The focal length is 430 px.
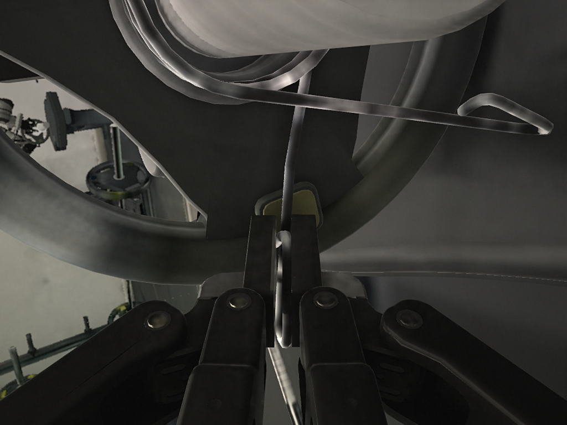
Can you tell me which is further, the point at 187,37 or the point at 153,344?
the point at 187,37

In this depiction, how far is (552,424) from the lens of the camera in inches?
2.96

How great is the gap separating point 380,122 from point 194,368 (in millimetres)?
139

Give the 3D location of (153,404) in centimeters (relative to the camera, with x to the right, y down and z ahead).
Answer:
(-3.2, 4.6, 10.5)

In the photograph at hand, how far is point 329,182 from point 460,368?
0.096 m

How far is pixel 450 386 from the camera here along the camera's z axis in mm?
98

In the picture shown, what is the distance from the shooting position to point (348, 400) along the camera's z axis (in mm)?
75

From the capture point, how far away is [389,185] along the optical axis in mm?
176

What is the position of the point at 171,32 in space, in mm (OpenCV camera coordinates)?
(-40, -64, 154)

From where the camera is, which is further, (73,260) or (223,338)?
(73,260)

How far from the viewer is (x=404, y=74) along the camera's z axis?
184mm

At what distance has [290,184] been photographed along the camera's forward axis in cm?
14.4

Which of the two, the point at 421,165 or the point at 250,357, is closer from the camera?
the point at 250,357

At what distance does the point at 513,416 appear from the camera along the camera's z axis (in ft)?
0.253

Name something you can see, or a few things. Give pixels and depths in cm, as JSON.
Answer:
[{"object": "silver spring barbell clip", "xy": [247, 91], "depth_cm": 11.9}]

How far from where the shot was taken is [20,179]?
0.429 feet

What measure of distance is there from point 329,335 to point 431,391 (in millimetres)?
35

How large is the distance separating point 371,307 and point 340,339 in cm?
1.9
